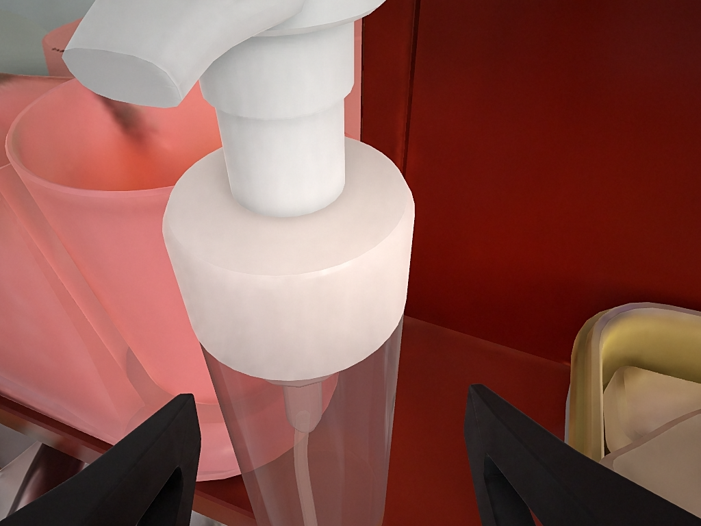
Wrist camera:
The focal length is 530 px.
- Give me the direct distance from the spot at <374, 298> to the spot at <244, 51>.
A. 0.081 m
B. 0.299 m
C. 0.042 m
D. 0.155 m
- C
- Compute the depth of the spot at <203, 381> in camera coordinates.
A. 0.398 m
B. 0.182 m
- B
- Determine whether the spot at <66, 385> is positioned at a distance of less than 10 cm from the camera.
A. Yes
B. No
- B
